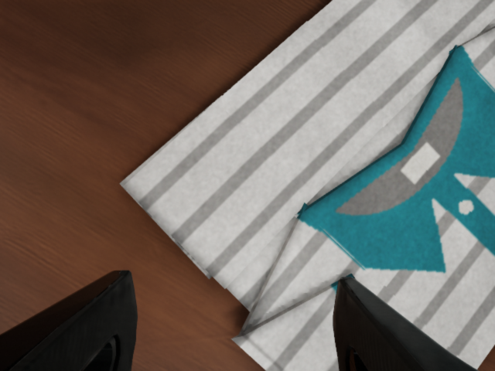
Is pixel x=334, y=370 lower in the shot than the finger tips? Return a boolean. True.
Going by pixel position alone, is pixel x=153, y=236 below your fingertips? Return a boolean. False.
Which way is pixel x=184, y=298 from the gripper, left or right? Left.
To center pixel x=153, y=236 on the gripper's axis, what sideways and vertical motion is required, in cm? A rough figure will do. 5cm left / 6cm down.
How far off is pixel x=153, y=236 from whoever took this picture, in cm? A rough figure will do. Approx. 21cm.
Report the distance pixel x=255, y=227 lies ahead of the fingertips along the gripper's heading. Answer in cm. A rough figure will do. Approx. 12cm.
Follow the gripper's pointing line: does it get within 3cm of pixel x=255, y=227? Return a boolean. False
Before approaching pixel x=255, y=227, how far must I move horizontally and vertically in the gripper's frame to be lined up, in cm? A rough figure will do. 1cm right / 5cm down.
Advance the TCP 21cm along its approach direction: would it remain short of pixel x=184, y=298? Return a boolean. False
